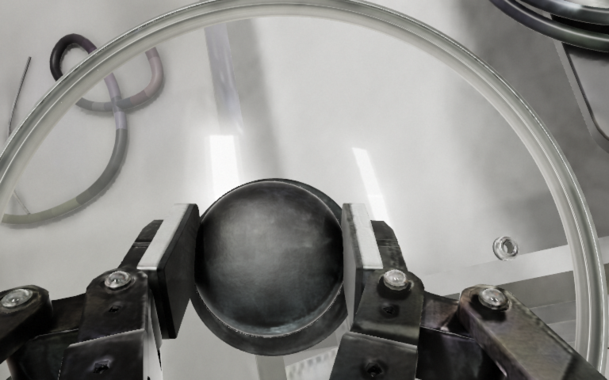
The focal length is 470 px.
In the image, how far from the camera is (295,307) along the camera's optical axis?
12.9cm

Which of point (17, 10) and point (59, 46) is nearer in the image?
point (59, 46)

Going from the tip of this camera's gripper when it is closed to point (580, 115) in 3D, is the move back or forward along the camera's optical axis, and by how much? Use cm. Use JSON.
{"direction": "forward", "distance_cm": 26.7}

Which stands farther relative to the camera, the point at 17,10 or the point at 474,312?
the point at 17,10

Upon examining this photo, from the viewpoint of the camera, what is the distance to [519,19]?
22.0 centimetres

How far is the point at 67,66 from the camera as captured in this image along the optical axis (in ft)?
1.43

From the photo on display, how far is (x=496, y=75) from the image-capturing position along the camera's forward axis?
0.20 meters

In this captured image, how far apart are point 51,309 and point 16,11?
0.51 metres

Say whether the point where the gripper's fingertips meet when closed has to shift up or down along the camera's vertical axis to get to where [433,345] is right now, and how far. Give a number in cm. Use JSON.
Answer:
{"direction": "down", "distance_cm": 2.0}

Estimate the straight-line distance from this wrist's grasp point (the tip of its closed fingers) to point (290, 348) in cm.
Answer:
4.0

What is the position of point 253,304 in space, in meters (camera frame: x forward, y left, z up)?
(0.129, 0.014, -0.032)

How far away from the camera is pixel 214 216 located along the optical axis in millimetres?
137

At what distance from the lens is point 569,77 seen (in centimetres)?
22.6

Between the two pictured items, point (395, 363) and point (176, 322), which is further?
point (176, 322)

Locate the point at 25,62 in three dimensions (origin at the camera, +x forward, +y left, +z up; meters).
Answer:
(0.466, 0.279, 0.127)

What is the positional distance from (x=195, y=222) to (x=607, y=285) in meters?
1.10

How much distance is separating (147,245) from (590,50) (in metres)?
0.21

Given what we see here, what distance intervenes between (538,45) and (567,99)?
2.34 inches

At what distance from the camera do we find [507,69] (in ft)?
1.47

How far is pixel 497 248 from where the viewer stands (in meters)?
0.17

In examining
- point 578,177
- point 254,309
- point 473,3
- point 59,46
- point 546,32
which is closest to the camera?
point 254,309

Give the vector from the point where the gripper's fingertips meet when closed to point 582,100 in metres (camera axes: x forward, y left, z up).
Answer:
(0.068, -0.138, 0.053)

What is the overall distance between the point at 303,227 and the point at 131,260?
0.153ft

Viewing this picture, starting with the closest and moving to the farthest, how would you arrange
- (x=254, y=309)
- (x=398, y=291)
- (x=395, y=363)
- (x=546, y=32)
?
(x=395, y=363), (x=398, y=291), (x=254, y=309), (x=546, y=32)

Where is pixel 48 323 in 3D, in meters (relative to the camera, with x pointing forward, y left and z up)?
(0.095, 0.052, -0.027)

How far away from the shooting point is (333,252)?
134 mm

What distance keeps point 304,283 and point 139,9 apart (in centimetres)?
36.1
